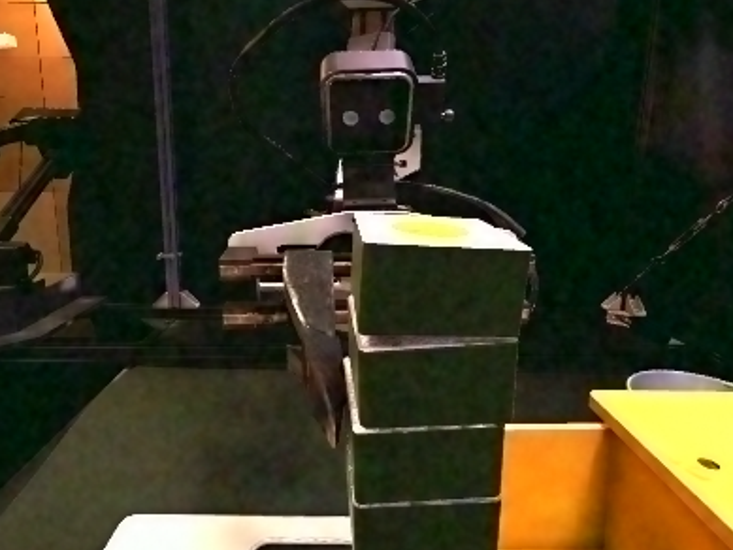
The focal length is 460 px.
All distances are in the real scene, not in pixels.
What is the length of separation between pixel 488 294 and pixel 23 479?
43.8 centimetres

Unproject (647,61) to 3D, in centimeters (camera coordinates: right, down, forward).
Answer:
(40.9, -32.0, 68.1)

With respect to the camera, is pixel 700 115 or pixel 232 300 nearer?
pixel 232 300

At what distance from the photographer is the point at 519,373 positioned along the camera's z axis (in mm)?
582

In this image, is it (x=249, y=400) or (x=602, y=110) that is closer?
(x=249, y=400)

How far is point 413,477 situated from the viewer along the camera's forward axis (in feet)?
0.38

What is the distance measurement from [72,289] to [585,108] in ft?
2.86

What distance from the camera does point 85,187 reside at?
0.79m

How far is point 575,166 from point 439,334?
0.74 meters

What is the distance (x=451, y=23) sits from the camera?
695mm

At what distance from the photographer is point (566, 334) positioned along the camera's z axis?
0.73m

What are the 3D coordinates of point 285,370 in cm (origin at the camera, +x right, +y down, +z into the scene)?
(-10.7, 11.6, 57.5)

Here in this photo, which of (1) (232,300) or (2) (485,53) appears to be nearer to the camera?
(1) (232,300)

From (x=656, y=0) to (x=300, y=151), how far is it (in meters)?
0.57

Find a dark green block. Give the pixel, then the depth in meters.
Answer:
(426, 541), 0.121 meters

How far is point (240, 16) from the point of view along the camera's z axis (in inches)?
25.45

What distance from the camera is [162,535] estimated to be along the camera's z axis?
1.030ft

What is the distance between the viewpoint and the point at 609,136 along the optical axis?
0.74m
